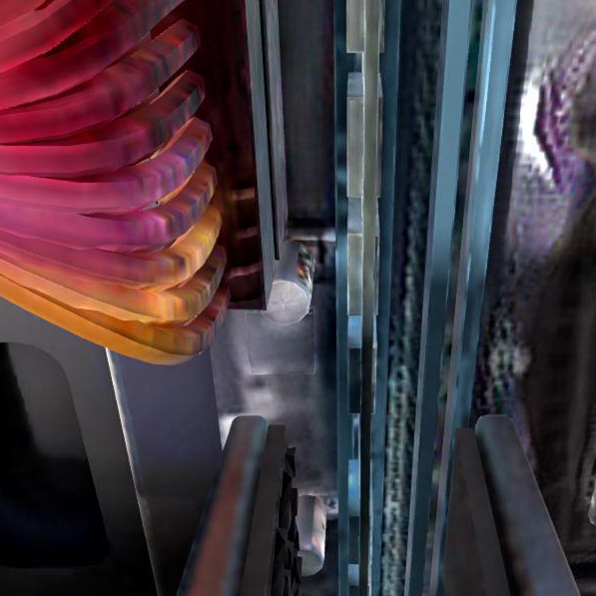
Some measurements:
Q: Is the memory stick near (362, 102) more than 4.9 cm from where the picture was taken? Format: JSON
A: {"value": true}
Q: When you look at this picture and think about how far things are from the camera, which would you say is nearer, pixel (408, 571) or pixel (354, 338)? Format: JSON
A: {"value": "pixel (354, 338)"}
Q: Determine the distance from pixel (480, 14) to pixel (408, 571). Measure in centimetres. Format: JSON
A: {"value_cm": 8.8}
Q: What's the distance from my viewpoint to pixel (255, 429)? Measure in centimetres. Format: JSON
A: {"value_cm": 7.8}
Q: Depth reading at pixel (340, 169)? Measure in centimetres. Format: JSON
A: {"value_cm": 8.4}
